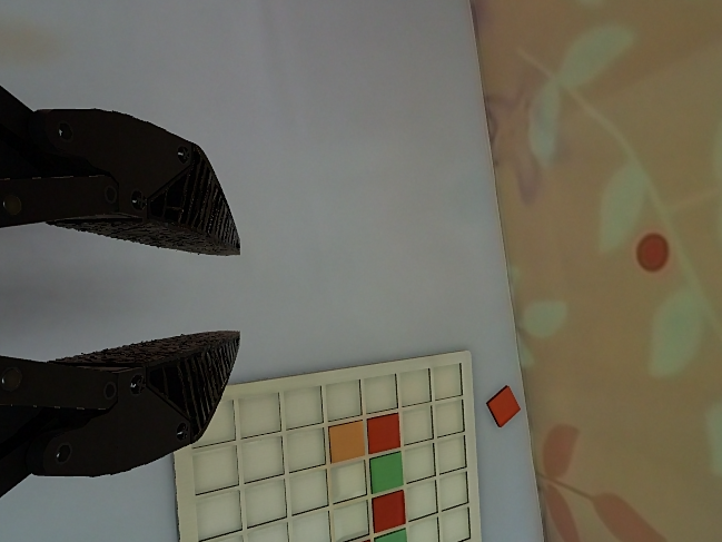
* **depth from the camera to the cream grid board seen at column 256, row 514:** 346 millimeters
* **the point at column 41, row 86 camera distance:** 314 millimeters
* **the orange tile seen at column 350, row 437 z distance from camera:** 369 millimeters
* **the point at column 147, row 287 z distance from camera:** 330 millimeters
